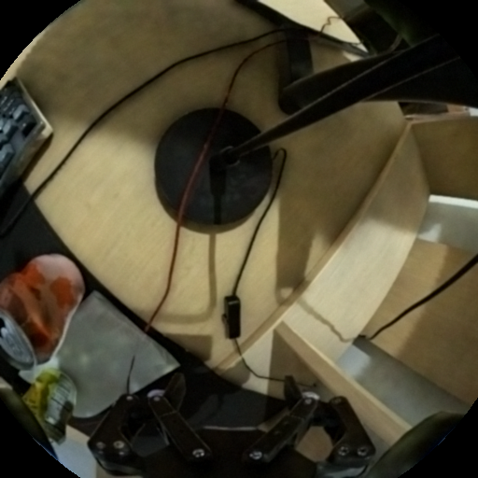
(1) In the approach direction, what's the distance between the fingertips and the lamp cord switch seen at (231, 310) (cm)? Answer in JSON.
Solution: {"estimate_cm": 6.3}
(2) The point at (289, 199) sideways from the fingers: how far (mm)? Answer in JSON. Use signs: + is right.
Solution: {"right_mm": 68}
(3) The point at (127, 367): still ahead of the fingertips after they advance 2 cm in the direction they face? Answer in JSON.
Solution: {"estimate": true}
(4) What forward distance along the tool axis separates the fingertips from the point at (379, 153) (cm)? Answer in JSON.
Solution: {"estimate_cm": 11.1}
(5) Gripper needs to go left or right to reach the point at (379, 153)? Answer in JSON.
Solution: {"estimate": "right"}
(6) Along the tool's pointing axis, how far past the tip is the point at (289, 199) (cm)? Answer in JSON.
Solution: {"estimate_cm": 7.0}
